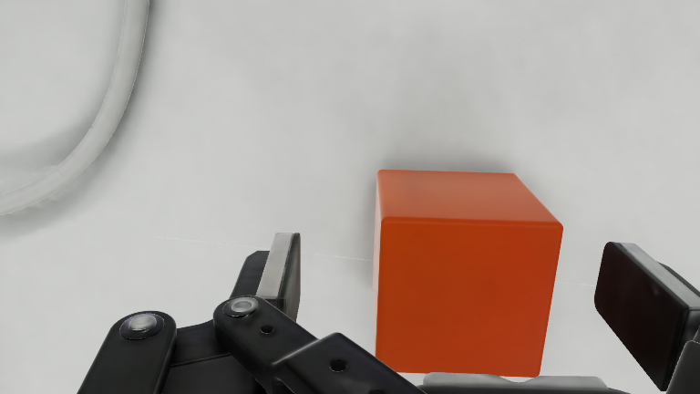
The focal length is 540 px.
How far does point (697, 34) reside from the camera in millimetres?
174

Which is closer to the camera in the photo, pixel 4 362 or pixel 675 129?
pixel 675 129

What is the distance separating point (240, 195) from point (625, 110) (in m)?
0.138

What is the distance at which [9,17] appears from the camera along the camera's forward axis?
17.8 cm

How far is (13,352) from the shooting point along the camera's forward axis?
0.222 m

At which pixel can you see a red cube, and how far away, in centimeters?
(461,252), 14.7 centimeters

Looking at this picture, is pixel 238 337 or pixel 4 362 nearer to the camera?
pixel 238 337

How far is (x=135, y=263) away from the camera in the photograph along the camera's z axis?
20.7 centimetres

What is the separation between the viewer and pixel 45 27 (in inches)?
7.04

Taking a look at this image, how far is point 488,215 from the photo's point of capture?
14.8 centimetres

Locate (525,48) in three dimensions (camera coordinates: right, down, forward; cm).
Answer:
(5.8, -4.9, 17.7)

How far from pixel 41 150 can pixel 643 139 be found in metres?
0.212

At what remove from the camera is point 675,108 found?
0.182 m

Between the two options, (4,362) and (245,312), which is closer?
(245,312)

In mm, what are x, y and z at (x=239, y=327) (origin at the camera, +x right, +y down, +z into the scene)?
(-21, 24, 100)

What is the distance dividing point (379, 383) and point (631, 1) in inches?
6.06

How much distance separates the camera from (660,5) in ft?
0.562
